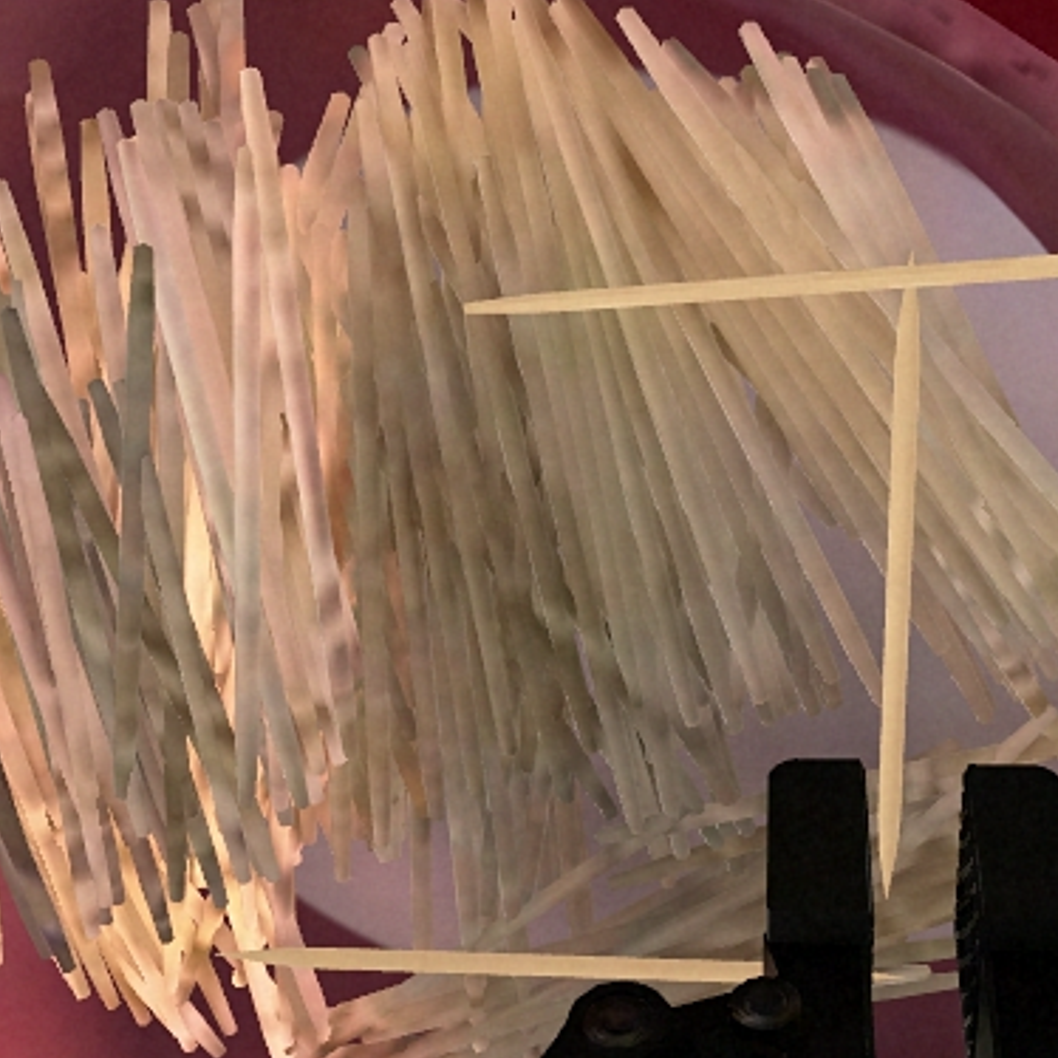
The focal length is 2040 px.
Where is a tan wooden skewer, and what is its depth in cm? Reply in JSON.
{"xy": [889, 782], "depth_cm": 17.9}
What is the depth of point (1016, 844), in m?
0.16
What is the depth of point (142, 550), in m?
0.17
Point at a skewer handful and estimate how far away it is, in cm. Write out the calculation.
Location: (612, 603)
Endpoints: (537, 579), (667, 540)
Size in pixels = sqrt((667 - 537)**2 + (579 - 540)**2) = 136 px
Physical size ~ 1.2 cm
Distance from the camera = focal length * physical size / size in pixels = 2040 * 1.2 / 136 = 18.0 cm
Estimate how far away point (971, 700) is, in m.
0.18
